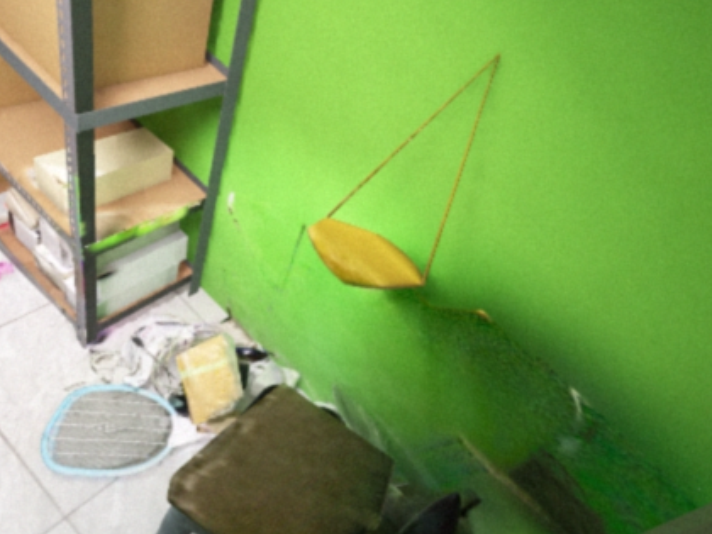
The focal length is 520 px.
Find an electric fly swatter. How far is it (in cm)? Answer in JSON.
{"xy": [109, 419], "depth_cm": 123.9}
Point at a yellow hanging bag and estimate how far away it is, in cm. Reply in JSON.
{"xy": [372, 268], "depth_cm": 91.7}
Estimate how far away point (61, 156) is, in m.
1.13
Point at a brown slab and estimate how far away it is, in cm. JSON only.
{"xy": [283, 522], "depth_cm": 84.7}
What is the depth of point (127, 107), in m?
0.91
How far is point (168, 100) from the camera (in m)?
0.98
